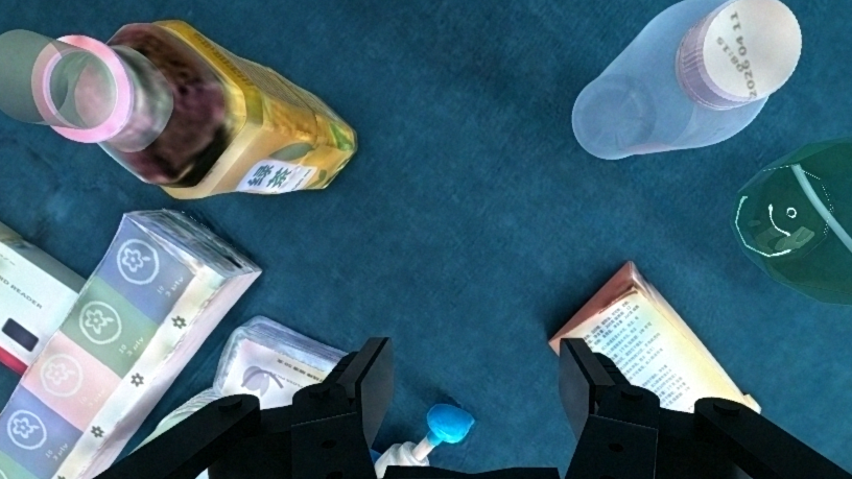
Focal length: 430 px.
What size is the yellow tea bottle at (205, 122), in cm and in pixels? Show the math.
True span: about 17.3 cm
Endpoints: (16, 29), (329, 183)
Span in the image = sqrt((329 - 16)^2 + (183 - 29)^2) = 349 px
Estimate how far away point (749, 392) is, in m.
0.325
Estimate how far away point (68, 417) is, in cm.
30.4
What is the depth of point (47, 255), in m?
0.336
